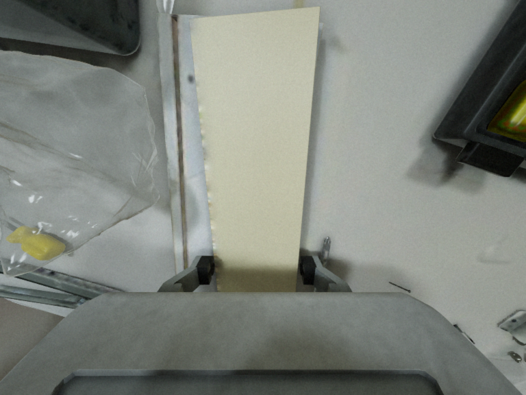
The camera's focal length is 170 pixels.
Compute the distance from the fingertips to pixel column 169, row 170.
Answer:
11.2 centimeters.
Compute the distance from the fingertips to pixel column 129, row 46.
Answer:
19.7 centimeters.
Compute the distance from the fingertips to pixel column 197, row 231.
Answer:
6.4 centimeters.
